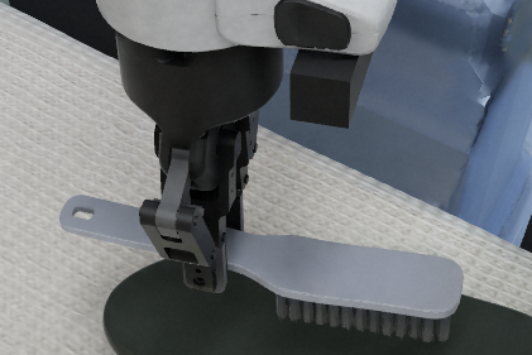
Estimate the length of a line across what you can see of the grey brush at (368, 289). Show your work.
True size ≈ 11.8 cm
Endpoints: (227, 269), (458, 303)
Size in pixels = √((458 − 227)² + (303 − 269)²) = 233 px
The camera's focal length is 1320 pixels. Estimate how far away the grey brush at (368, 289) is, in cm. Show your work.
Depth = focal length × true size ÷ size in pixels = 1320 × 11.8 ÷ 233 = 66.8 cm
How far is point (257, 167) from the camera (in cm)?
88.8
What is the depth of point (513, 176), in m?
1.394
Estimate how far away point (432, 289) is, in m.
0.663
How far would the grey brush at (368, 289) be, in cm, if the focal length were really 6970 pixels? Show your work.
Depth = focal length × true size ÷ size in pixels = 6970 × 11.8 ÷ 233 = 353.0 cm
